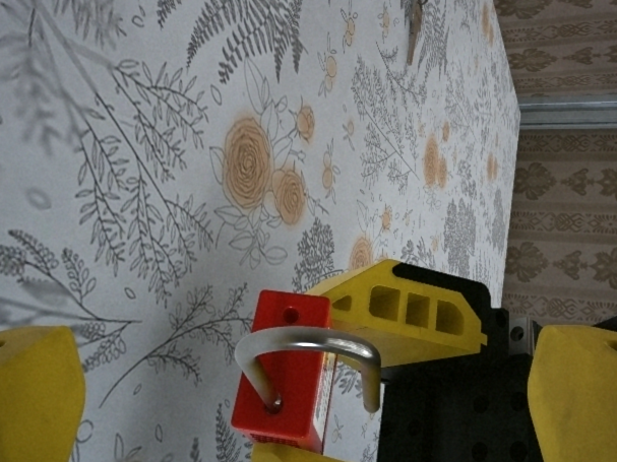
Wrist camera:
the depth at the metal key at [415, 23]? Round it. 44 centimetres
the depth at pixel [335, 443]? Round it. 37 centimetres
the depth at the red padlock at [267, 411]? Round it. 16 centimetres
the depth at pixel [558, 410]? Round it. 8 centimetres
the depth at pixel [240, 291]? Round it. 26 centimetres
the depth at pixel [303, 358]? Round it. 16 centimetres
